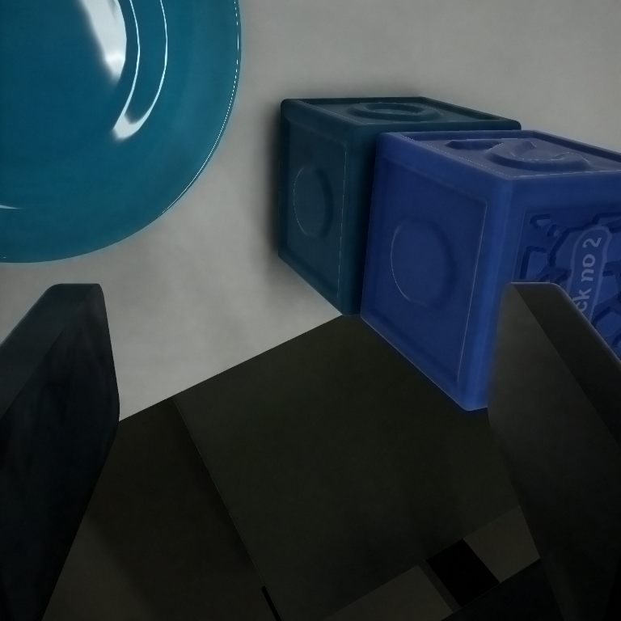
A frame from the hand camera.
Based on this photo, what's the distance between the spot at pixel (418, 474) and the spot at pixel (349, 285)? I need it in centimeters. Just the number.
84.9
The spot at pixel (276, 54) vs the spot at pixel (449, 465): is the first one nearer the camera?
yes
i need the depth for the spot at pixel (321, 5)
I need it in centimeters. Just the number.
21.5
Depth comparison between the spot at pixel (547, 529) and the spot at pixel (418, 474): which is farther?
spot at pixel (418, 474)
